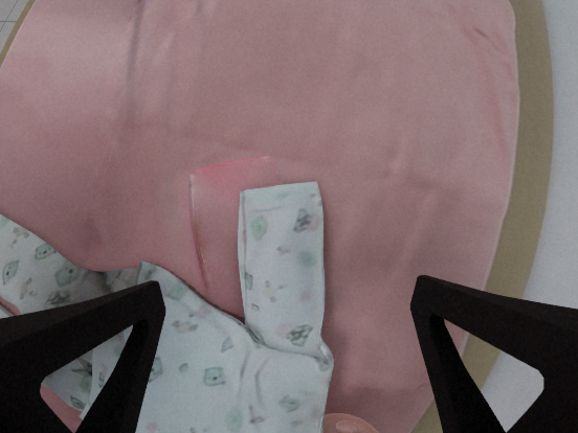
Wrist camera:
### between point (385, 168) and the white patterned baby clothes at (239, 418) which is further from camera
Point (385, 168)

### Guess how far point (229, 209) is from the lens.
Approximately 24.4 centimeters

### If you stretched a string from the white patterned baby clothes at (239, 418) straight to point (441, 106), how long would it be?
Approximately 36.1 centimeters

### Camera distance of point (441, 106)?
Approximately 27.4 centimeters

